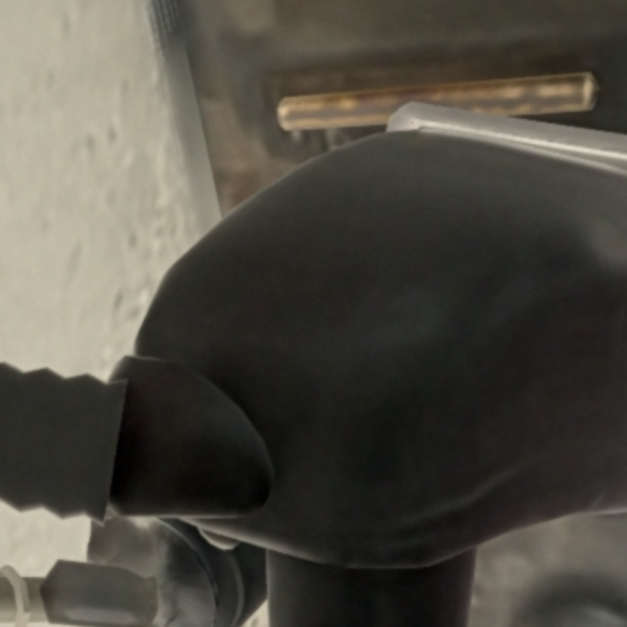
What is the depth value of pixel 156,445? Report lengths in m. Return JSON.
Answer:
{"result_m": 0.134}
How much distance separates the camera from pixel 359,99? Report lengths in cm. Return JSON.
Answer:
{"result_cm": 31.9}
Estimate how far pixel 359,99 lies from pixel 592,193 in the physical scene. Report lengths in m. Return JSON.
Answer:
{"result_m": 0.170}
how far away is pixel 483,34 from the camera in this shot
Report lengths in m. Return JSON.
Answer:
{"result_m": 0.302}
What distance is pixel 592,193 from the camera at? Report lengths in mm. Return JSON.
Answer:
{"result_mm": 155}
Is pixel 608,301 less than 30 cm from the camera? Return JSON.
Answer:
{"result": true}
